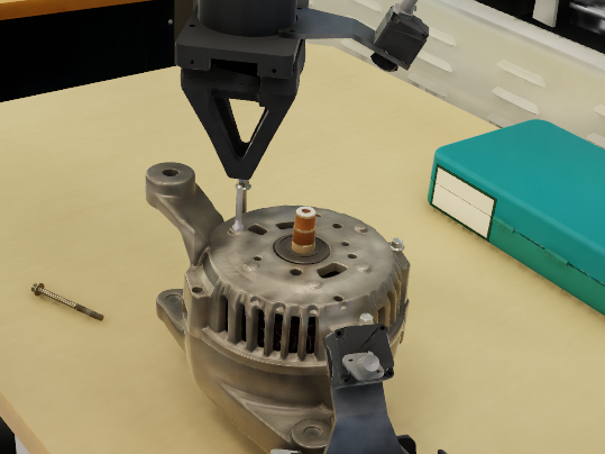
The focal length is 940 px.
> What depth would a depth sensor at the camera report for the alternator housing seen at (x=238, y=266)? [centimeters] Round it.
55
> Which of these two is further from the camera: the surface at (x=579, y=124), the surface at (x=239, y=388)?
surface at (x=579, y=124)
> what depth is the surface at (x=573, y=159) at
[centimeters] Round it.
87
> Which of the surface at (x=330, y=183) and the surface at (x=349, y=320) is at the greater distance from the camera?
surface at (x=330, y=183)
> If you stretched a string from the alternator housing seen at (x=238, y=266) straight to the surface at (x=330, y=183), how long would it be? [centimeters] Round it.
37
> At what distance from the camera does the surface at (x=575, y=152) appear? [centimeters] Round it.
89
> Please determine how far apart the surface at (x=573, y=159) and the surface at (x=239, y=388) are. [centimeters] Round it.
46
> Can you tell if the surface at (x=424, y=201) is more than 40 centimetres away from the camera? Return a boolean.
true
